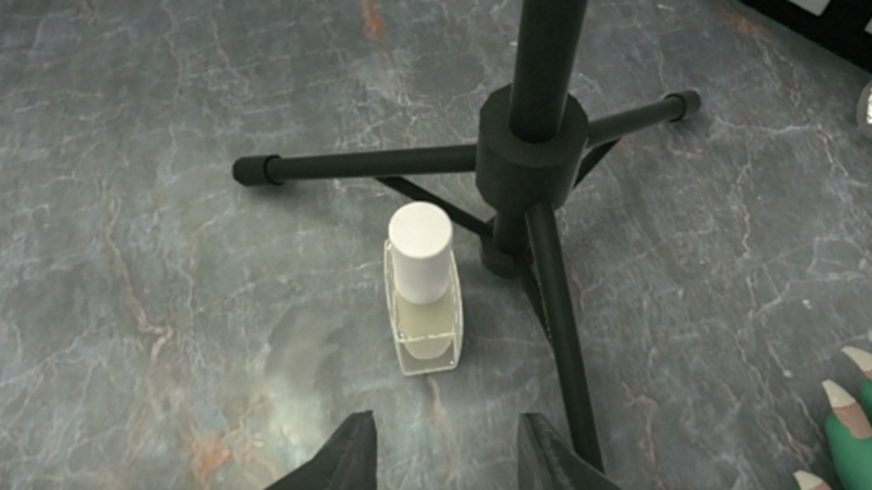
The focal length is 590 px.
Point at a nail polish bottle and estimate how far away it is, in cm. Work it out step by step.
Location: (438, 350)
Endpoints: (387, 308), (461, 298)
Apparent span = √((461 - 387)² + (308 - 298)²) = 75 px
Real span ≈ 2.2 cm
Distance from the camera = focal length · real span / apparent span = 590 · 2.2 / 75 = 17.3 cm
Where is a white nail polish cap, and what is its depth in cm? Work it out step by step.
Location: (421, 225)
Endpoints: (391, 253), (451, 253)
Apparent span = 451 - 391 = 60 px
Real span ≈ 1.5 cm
Distance from the camera = focal length · real span / apparent span = 590 · 1.5 / 60 = 14.8 cm
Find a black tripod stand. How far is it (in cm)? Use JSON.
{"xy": [545, 157], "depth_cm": 14.1}
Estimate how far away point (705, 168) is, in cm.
23.6
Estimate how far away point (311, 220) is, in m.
0.22
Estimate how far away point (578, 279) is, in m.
0.21
